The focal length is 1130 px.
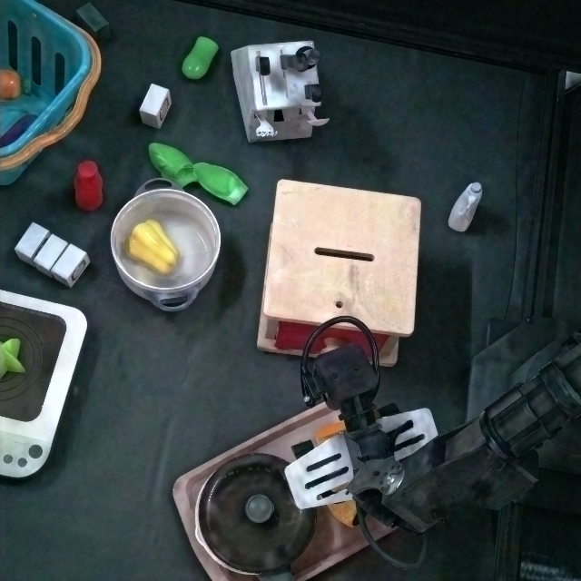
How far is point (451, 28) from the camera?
4.462 ft

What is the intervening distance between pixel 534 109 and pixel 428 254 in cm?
23.7

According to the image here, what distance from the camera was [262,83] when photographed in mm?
1186

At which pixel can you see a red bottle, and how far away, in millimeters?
[83, 195], 1206 millimeters

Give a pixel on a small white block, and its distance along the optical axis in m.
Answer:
(159,99), 1.261 m

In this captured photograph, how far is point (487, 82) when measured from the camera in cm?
135.2

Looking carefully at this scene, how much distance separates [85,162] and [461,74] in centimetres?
46.9

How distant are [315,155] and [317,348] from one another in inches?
9.48

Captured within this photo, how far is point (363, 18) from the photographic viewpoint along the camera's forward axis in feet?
4.412

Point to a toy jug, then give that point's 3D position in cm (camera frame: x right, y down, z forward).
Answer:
(457, 213), at (18.5, -8.5, 124.8)

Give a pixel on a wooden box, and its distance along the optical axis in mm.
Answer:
[310,288], 1117 mm

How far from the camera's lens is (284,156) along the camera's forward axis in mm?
1290

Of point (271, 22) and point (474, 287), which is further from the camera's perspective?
point (271, 22)

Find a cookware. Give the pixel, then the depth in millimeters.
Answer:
(248, 489), 1103 millimeters

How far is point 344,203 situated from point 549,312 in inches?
10.94

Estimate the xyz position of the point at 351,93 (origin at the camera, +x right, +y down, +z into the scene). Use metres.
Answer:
(0.072, -0.232, 1.329)

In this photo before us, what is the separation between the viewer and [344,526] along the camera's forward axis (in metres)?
1.145

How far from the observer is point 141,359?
46.83 inches

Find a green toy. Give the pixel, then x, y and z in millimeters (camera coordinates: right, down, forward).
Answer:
[231,190], at (-66, -112, 1264)

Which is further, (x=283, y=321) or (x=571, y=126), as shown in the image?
(x=571, y=126)

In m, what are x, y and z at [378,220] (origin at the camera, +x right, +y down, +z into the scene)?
(0.089, -0.071, 1.150)

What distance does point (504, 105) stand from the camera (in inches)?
52.87

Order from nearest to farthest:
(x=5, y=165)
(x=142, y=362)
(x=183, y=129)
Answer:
(x=5, y=165) → (x=142, y=362) → (x=183, y=129)
